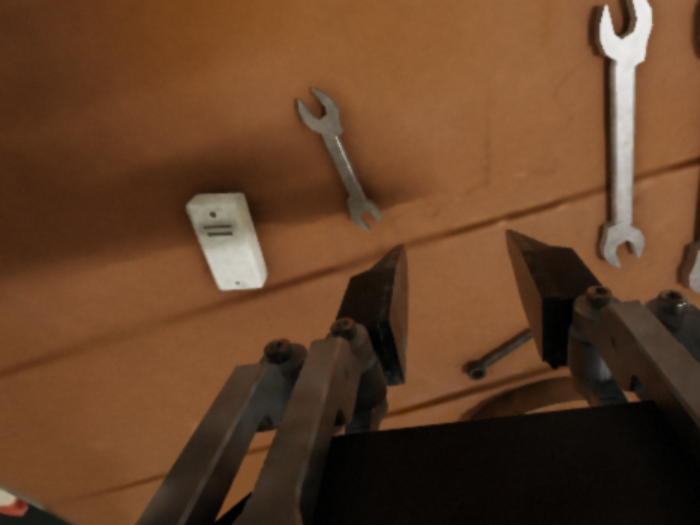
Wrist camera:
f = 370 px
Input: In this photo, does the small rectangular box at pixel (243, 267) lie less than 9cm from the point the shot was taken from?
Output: no
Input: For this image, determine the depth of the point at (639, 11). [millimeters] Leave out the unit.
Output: 121
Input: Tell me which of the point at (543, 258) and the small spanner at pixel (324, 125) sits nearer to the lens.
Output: point at (543, 258)
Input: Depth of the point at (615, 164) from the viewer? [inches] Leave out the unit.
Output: 6.1
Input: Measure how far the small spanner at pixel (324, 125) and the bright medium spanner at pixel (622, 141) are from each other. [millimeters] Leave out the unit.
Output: 139
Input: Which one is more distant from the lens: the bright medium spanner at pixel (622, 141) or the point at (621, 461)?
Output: bright medium spanner at pixel (622, 141)
